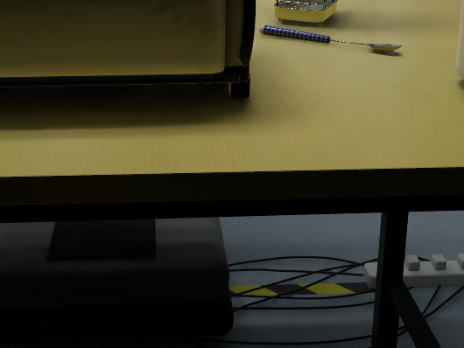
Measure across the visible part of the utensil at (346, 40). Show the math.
True size: about 18.5 cm
Edge pixels: (259, 28), (398, 48)
Size in pixels = sqrt((398 - 259)^2 + (48 - 28)^2) = 140 px
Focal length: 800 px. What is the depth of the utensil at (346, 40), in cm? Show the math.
Distance from the camera = focal length * true size / size in pixels = 800 * 18.5 / 140 = 105.7 cm
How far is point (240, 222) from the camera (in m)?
2.037
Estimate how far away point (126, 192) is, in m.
0.618
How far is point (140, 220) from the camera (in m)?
1.604
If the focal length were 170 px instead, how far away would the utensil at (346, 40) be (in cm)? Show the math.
Distance from the camera = focal length * true size / size in pixels = 170 * 18.5 / 140 = 22.5 cm
